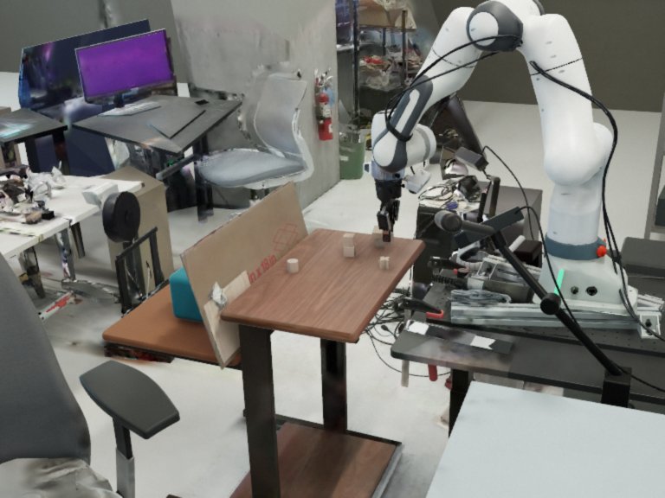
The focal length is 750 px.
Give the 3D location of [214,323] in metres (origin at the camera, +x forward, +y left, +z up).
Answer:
(1.795, 0.283, -0.179)

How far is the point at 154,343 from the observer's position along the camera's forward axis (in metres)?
1.931

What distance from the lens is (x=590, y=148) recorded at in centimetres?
153.8

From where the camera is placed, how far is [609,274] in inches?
65.23

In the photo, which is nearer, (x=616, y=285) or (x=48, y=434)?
(x=48, y=434)

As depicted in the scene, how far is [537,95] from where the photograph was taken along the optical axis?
5.269 feet

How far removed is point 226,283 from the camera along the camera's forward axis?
1868 mm

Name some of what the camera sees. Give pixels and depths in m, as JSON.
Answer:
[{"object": "coiled grey cable", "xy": [477, 296], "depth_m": 1.705}, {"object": "cardboard sheet", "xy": [239, 248], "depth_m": 1.937}, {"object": "long black angled strip", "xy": [461, 335], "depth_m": 1.668}, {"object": "light grey chair", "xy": [226, 182], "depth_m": 3.909}]

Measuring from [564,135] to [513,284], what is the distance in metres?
0.421

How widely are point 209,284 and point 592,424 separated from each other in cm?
95.6

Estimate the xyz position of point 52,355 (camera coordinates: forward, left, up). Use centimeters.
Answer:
(144.3, 54.0, -20.6)

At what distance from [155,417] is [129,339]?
2.332ft

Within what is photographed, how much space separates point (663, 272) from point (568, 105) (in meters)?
1.694

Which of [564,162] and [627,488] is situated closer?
[627,488]

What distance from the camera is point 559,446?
3.763 feet

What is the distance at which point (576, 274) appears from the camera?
1665 millimetres

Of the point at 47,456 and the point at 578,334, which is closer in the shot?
the point at 578,334

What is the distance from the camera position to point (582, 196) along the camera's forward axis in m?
1.645
